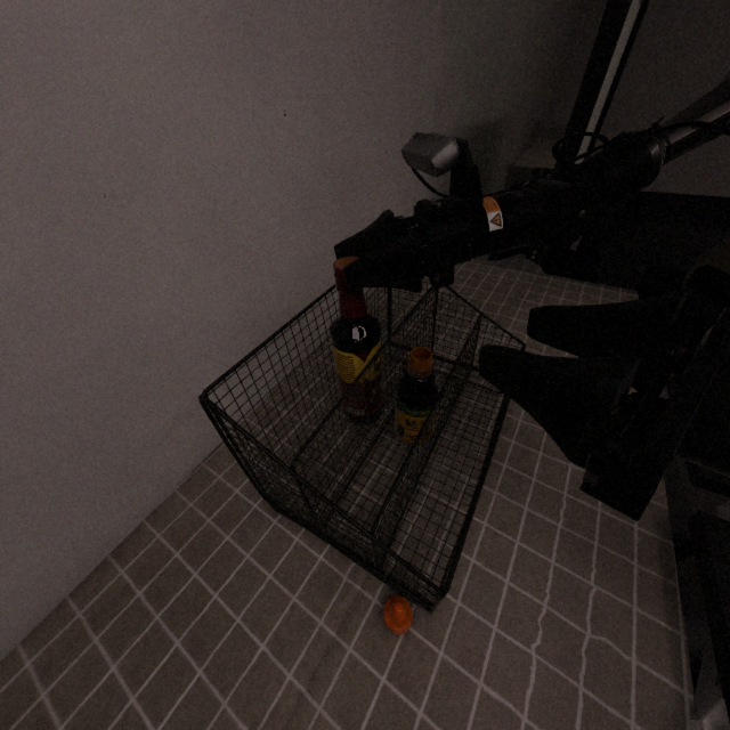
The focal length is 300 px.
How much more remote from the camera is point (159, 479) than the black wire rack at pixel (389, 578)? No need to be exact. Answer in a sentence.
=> Depth difference is 0.10m.
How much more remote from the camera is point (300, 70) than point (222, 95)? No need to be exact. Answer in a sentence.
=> Depth difference is 0.08m.
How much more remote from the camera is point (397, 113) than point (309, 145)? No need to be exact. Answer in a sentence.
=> Depth difference is 0.19m.
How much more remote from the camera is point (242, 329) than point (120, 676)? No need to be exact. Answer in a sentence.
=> Depth difference is 0.16m.
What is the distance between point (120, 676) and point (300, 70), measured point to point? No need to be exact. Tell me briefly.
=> Looks like 0.74m.
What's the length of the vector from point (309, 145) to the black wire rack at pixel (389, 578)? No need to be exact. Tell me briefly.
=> Estimated: 0.59m.
